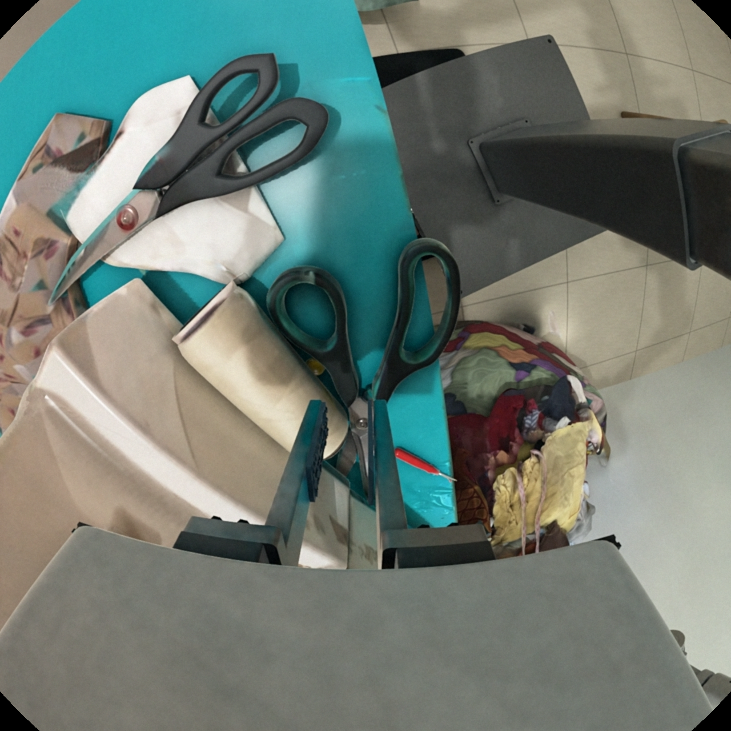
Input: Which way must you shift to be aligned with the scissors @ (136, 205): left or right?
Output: left
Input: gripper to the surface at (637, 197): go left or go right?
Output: right
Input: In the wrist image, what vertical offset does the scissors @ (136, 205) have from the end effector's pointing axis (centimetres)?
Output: up by 11.6 centimetres
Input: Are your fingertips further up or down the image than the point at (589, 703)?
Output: up
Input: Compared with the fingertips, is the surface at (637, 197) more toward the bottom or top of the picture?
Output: top
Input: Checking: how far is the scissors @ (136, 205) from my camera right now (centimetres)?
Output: approximately 14.0 centimetres
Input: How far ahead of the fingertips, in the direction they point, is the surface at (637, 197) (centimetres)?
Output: approximately 15.3 centimetres
